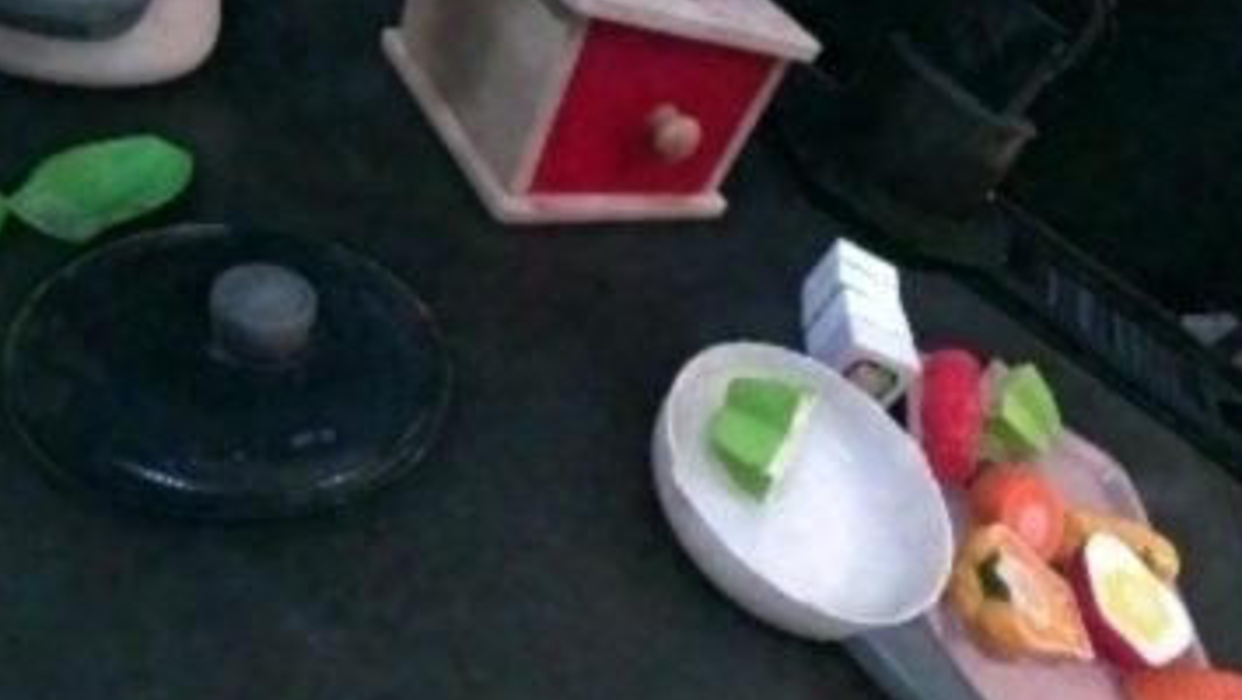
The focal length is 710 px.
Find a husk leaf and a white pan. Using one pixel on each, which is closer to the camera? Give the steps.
Husk leaf: pixel (61, 183), depth ≈ 22.6 cm
White pan: pixel (872, 495), depth ≈ 29.3 cm
Compare the depths: 22.6 < 29.3
Answer: husk leaf
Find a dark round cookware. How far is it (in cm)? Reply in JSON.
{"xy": [134, 418], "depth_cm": 17.9}
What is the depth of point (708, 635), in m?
0.23
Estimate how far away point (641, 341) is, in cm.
31.0
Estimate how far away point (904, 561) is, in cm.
26.9
